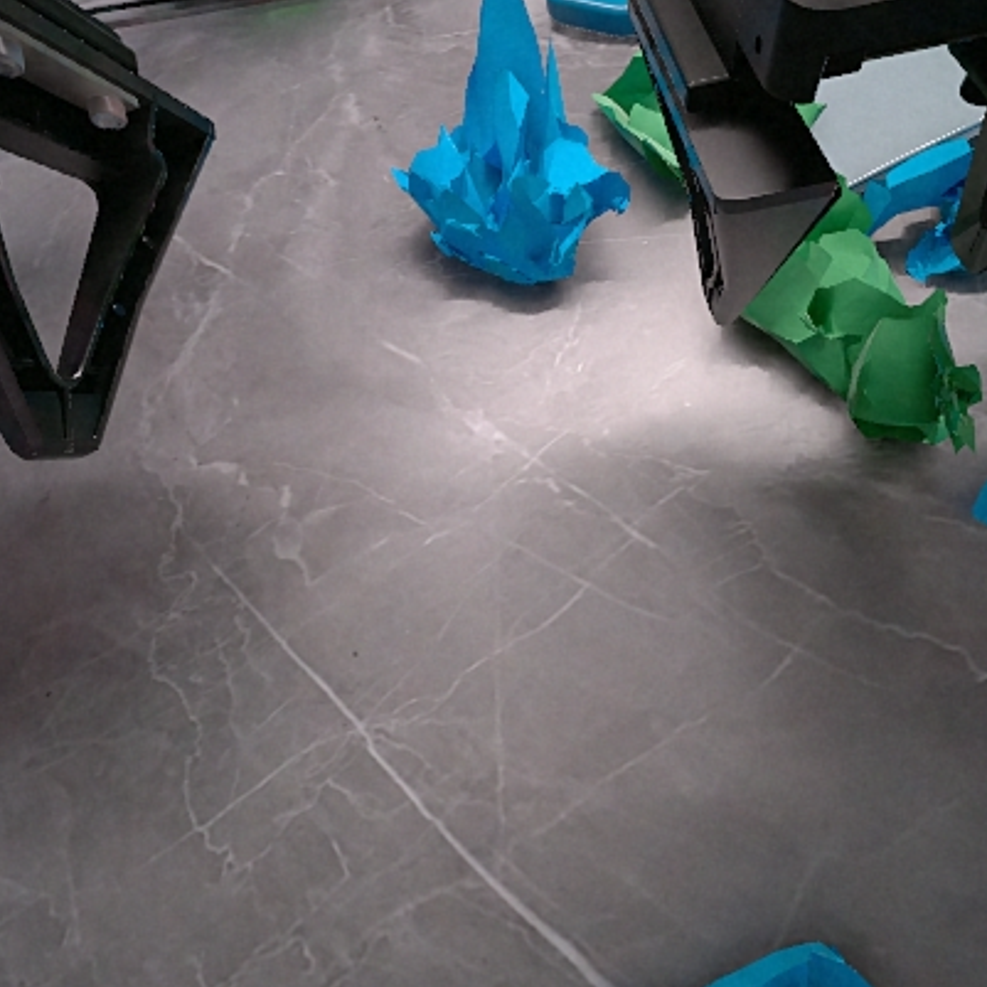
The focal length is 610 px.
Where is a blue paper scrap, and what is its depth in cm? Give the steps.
Location: (491, 166)
Edge pixels: (411, 195), (565, 113)
Span in pixels = √((565 − 411)² + (195 − 113)²) = 174 px
Physical span ≈ 6.7 cm
Distance from the camera = focal length × physical span / span in pixels = 610 × 6.7 / 174 = 23.5 cm
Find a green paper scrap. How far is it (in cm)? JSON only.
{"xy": [852, 286], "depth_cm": 18.7}
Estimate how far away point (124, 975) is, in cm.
15.6
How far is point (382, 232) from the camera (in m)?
0.260
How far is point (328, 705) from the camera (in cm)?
17.8
